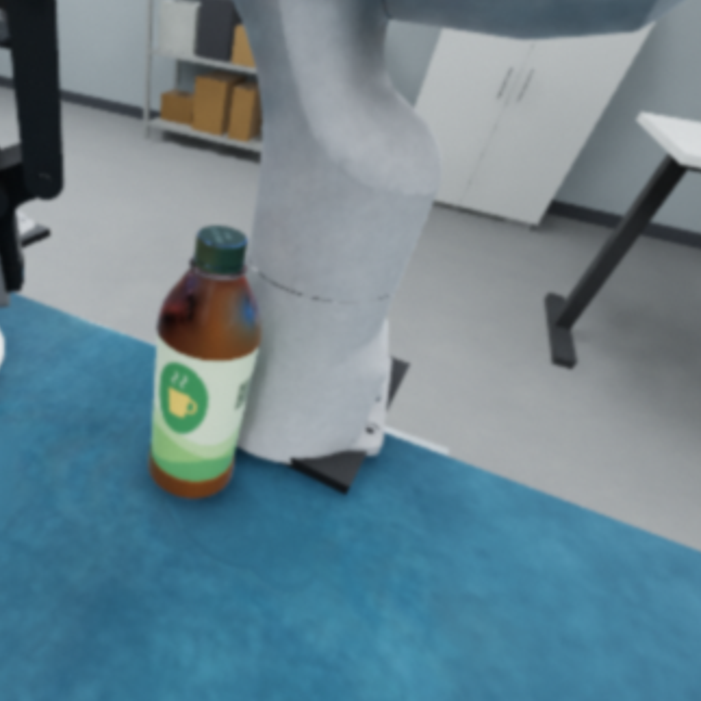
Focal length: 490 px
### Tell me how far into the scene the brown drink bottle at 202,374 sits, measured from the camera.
27.7 centimetres.

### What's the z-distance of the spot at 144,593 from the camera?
26.6 centimetres.

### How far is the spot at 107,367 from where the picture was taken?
42.8 centimetres.

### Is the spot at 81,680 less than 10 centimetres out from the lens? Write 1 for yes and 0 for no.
0

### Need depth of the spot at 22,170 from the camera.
13.8 centimetres.

